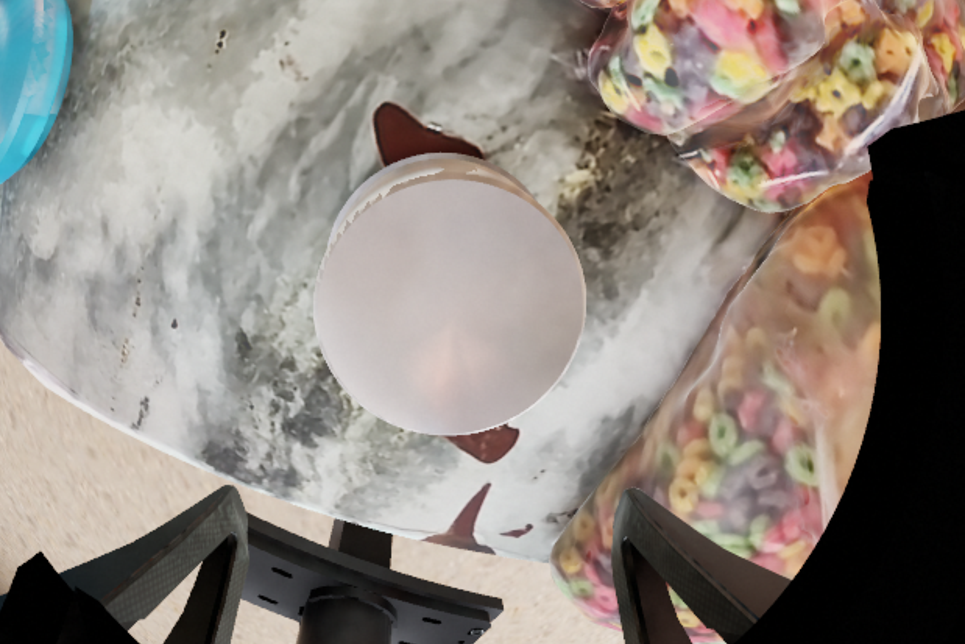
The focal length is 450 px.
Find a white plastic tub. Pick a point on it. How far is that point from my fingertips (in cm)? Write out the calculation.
Where the fingertips would meet: at (425, 521), depth ≈ 9.6 cm
White plastic tub: at (423, 268), depth ≈ 13.8 cm
Ahead = object depth - fingertip depth = 13.8 - 9.6 = 4.2 cm
Right of the fingertips ≈ -0.1 cm
Down from the fingertips ≈ -6.0 cm
Straight-line distance = √(ahead² + right² + down²) = √(4.2² + (-0.1)² + (-6.0)²) = 7.3 cm
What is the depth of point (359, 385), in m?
0.145
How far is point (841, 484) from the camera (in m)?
0.106
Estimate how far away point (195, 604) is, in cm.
7.4
